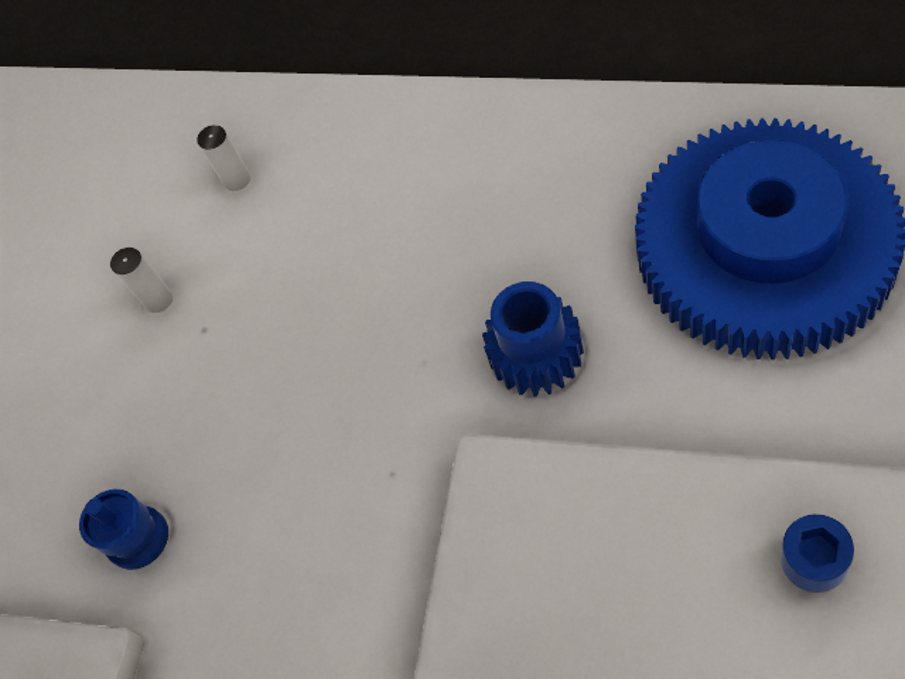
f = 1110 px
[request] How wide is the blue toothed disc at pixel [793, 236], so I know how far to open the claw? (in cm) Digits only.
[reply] 6.2
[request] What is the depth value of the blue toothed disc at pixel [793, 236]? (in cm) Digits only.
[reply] 24.8
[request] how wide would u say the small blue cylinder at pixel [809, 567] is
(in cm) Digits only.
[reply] 1.3
